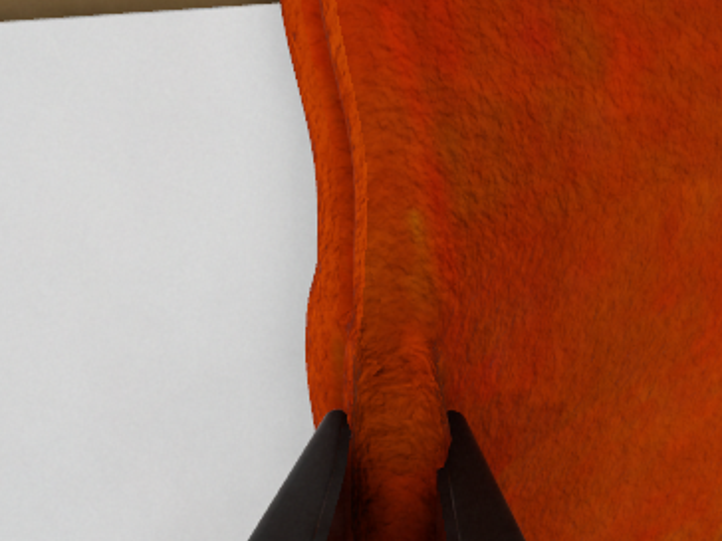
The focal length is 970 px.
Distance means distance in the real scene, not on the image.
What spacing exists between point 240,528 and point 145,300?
0.116 ft

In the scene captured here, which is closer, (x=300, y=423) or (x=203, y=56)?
(x=203, y=56)

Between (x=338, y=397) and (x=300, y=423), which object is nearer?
(x=338, y=397)

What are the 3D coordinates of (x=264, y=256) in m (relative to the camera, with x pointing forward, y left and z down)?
(0.117, 0.011, -0.002)

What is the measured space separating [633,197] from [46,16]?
0.223 feet

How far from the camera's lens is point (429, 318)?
96 mm

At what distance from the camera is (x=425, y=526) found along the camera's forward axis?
0.089 m

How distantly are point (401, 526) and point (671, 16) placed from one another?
6.6 cm

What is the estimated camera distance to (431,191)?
98 mm

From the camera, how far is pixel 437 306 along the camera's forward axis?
96 millimetres

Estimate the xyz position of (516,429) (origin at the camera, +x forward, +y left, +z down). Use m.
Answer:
(0.116, -0.019, 0.019)

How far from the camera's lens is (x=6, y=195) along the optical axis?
10.3cm

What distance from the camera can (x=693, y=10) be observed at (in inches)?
4.41

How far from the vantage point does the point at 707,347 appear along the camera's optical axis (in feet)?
0.431

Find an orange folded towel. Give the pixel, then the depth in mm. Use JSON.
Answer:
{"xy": [707, 216], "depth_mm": 121}

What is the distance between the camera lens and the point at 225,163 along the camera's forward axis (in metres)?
0.111

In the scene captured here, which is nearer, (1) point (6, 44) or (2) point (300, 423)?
(1) point (6, 44)

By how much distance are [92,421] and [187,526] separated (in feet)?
0.066
